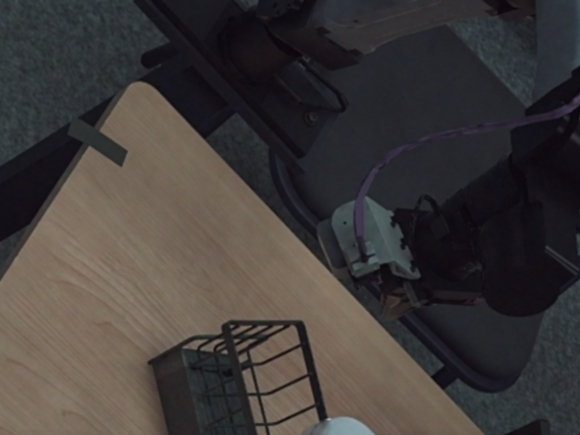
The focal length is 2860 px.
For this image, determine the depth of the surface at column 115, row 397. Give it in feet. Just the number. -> 7.9
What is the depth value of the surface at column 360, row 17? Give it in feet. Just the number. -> 8.1
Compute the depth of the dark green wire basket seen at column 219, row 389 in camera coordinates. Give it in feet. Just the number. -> 8.0
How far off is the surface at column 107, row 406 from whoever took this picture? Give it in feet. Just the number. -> 7.8
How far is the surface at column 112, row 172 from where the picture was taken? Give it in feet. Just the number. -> 8.2
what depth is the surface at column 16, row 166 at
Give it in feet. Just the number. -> 9.3
